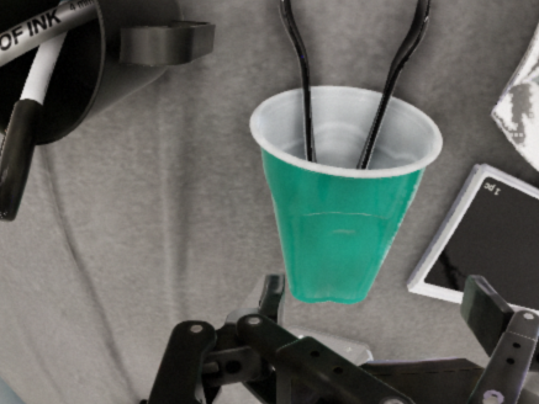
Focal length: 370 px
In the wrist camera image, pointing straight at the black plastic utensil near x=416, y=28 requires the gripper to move up.
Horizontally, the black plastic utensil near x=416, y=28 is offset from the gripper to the right.
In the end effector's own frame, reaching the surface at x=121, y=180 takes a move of 17 cm left, 4 cm up and 9 cm forward.
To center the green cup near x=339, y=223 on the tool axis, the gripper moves 2 cm left and 3 cm up.
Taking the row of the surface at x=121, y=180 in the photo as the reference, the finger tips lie below it.
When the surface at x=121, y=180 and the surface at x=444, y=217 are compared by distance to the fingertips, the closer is the surface at x=444, y=217.
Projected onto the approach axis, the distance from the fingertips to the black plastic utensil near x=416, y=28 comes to 5 cm.
